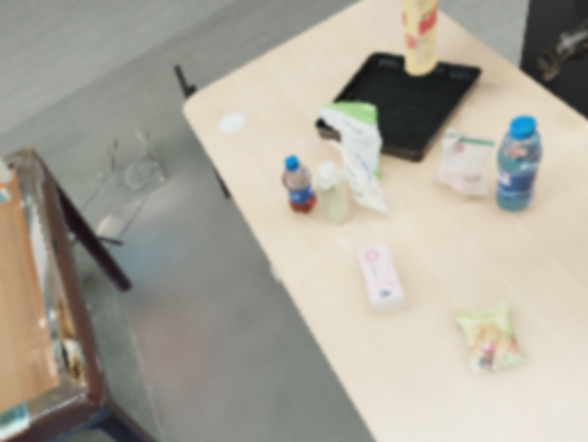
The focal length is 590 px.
> Distance from camera: which is greater, the green snack bag located at column 495, row 340 or the surface at column 506, row 85?
surface at column 506, row 85
> Estimate depth: the large blue bottle located at column 511, row 156. Give it in cm. Leave out the unit.
122
> How far does the camera sit from the surface at column 440, row 282, in cm? Leave out the unit.
125
> Along the camera's optical axis, how much farther is the surface at column 335, row 60 than the surface at column 30, row 271, in cm? Leave out the unit.
30
